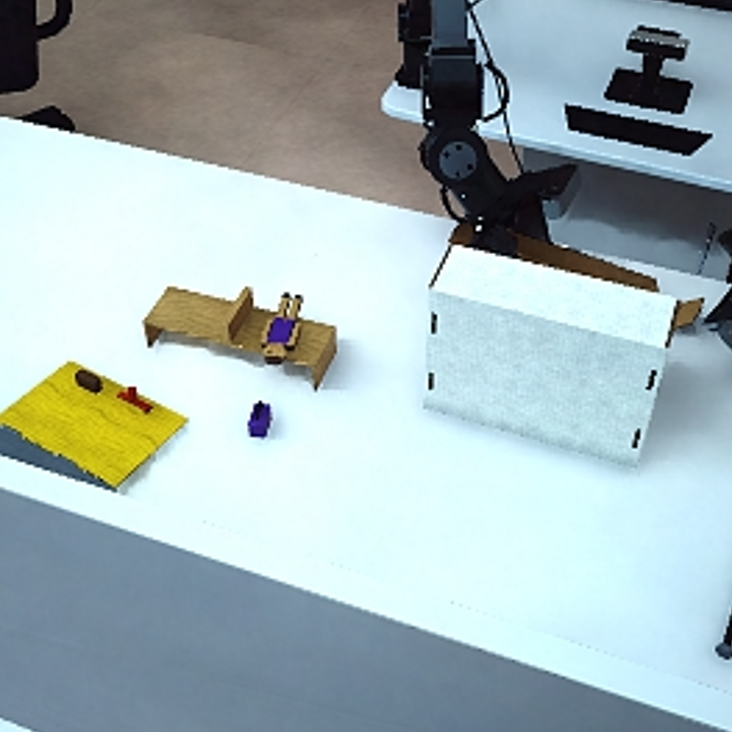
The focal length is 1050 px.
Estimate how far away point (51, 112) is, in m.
2.621
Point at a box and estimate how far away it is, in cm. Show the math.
Pixel: (574, 346)
Endpoints: (426, 325), (659, 383)
Apparent span = √((659 - 426)² + (383 - 325)²) = 240 px
Physical span ≈ 22.8 cm
Distance = focal length × physical span / apparent span = 1050 × 22.8 / 240 = 99.8 cm
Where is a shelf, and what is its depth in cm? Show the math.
Pixel: (201, 318)
Endpoints: (147, 314), (266, 320)
Apparent span = √((266 - 147)² + (320 - 314)²) = 119 px
Physical span ≈ 12.3 cm
Distance = focal length × physical span / apparent span = 1050 × 12.3 / 119 = 108.5 cm
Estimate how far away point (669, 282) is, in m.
1.174
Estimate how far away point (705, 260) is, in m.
1.609
